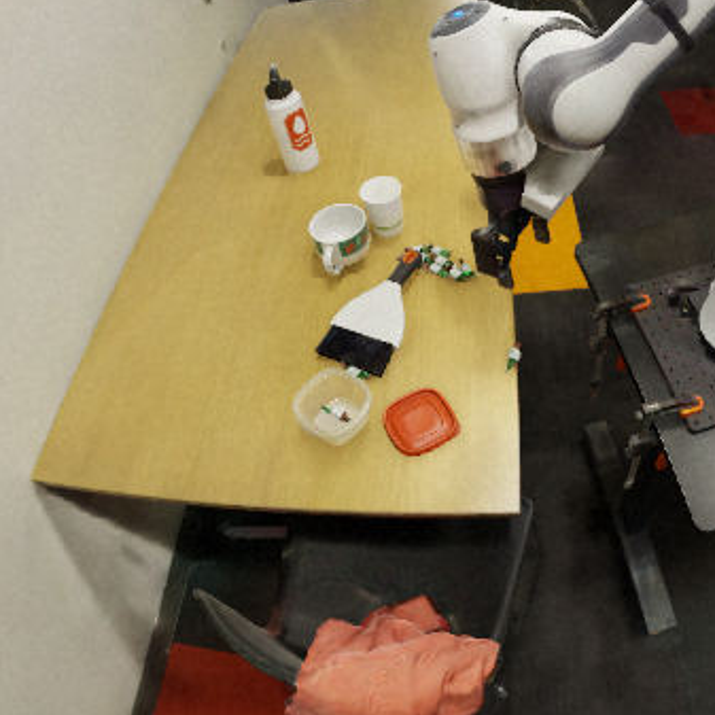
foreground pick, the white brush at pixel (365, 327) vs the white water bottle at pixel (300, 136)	the white brush
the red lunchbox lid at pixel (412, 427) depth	1032 mm
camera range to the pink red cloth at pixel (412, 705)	694 mm
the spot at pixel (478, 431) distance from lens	1009 mm
